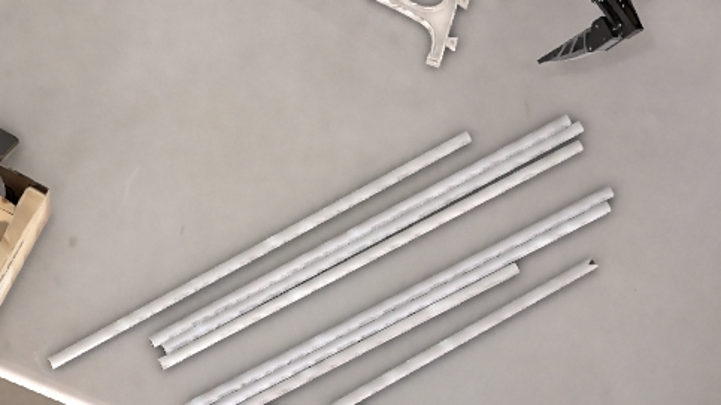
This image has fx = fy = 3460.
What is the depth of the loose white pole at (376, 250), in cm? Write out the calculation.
True size ≈ 49.3 cm
Opposite edges: (159, 365), (580, 144)
Apparent size = √((580 - 159)² + (365 - 144)²) = 475 px
Depth = focal length · true size / apparent size = 3460 · 49.3 / 475 = 359.1 cm
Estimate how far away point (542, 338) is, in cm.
354.0
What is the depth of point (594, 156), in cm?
359.5
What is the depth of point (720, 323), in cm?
355.2
